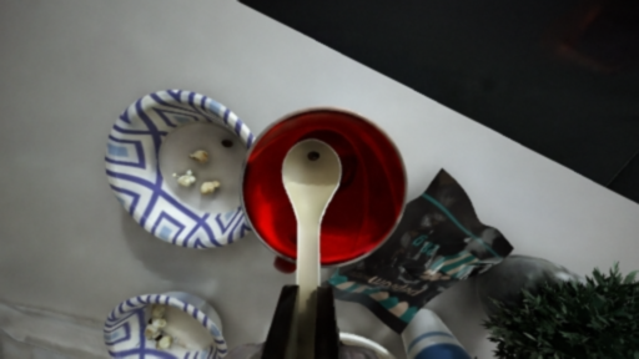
In this image, the depth of the cream spoon at (x=310, y=182) is roughly 4.8 inches.
Measured from the camera, pixel (x=467, y=104) is 16.0 inches away.
Measured in 3D, the distance from the cream spoon at (x=310, y=182) to pixel (x=117, y=308) is 11.0 inches.
From the lens, the patterned bowl at (x=204, y=329) is about 10.4 inches away.
